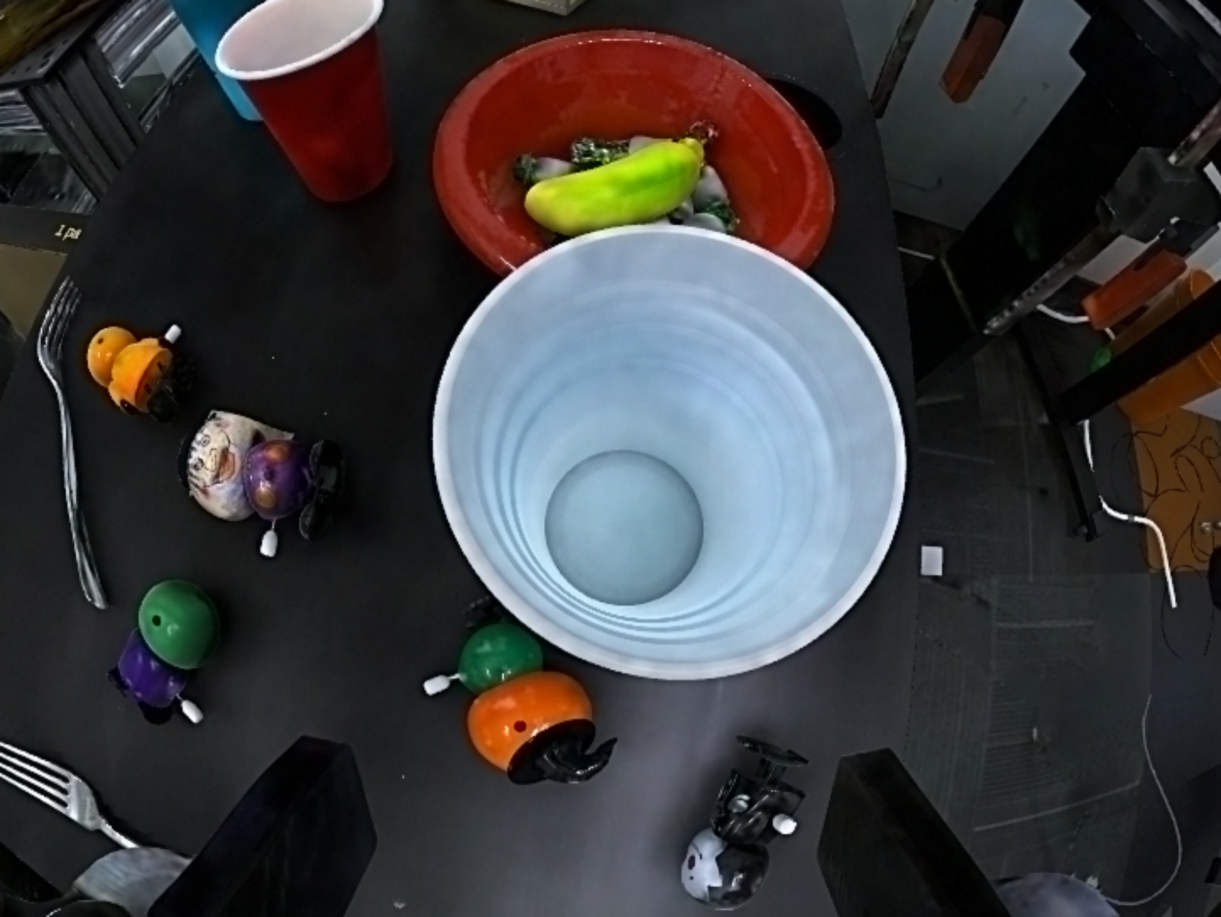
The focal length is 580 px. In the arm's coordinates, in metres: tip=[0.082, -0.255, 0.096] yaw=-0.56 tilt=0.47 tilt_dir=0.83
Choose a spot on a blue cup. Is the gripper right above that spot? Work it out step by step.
Blue cup: pixel (575, 420)
Spot straight below the gripper: (574, 699)
Error right in the image ≈ -0.002 m
Error up in the image ≈ 0.090 m
Image right, in the arm's axes = (cos(yaw), sin(yaw)) = (cos(-0.56), sin(-0.56)) = (0.847, -0.531)
Image up, in the arm's axes = (-sin(yaw), cos(yaw)) = (0.531, 0.847)
Move = error right × image right + error up × image up = -0.002 × (0.847, -0.531) + 0.090 × (0.531, 0.847) = (0.046, 0.077) m
Goal = tip + move = (0.082, -0.255) + (0.046, 0.077) = (0.128, -0.178) m
Length of the move = √(0.046² + 0.077²) = 0.090 m
Lined up (within 0.02 m)? 0.090 ≥ 0.02, so no
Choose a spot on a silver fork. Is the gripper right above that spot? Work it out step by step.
Silver fork: pixel (73, 503)
Spot straight below the gripper: (574, 699)
Error right in the image ≈ -0.233 m
Error up in the image ≈ 0.045 m
Image right, in the arm's axes = (cos(yaw), sin(yaw)) = (cos(-0.56), sin(-0.56)) = (0.847, -0.531)
Image up, in the arm's axes = (-sin(yaw), cos(yaw)) = (0.531, 0.847)
Move = error right × image right + error up × image up = -0.233 × (0.847, -0.531) + 0.045 × (0.531, 0.847) = (-0.173, 0.162) m
Goal = tip + move = (0.082, -0.255) + (-0.173, 0.162) = (-0.091, -0.093) m
Length of the move = √((-0.173)² + 0.162²) = 0.237 m
Lined up (within 0.02 m)? 0.237 ≥ 0.02, so no
